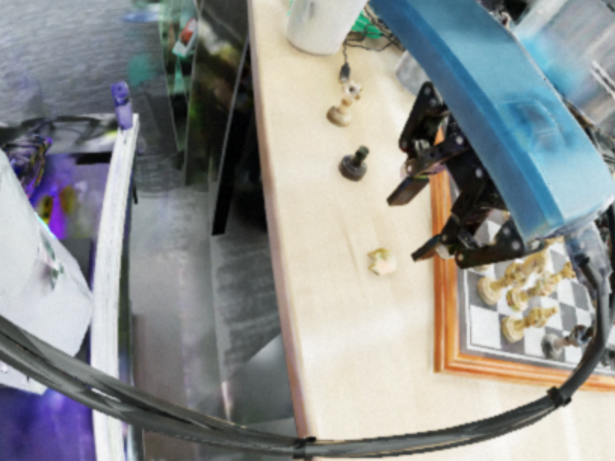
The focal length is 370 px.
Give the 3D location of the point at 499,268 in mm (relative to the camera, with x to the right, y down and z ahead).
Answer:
(215, 39, 374)

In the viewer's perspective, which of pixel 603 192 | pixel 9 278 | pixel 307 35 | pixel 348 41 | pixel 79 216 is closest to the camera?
pixel 603 192

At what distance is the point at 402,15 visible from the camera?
0.433ft

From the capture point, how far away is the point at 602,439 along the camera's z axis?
1.064 feet

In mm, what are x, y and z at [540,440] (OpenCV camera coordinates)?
(257, 225, 301)

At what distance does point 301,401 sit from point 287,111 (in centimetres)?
31.4

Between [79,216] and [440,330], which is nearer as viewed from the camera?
[440,330]

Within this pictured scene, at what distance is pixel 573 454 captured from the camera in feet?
0.992

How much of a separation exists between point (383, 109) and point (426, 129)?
8.75 inches

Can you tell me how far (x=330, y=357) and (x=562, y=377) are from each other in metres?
0.286

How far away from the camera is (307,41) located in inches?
18.52

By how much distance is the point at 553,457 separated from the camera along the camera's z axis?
294 mm

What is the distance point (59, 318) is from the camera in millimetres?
275

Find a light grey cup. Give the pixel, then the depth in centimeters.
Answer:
[321, 14], 42.9 centimeters

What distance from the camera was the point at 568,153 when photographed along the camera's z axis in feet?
0.314

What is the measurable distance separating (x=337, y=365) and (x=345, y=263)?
0.311 ft

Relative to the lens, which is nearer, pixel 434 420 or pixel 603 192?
pixel 603 192

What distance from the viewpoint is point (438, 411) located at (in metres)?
0.290
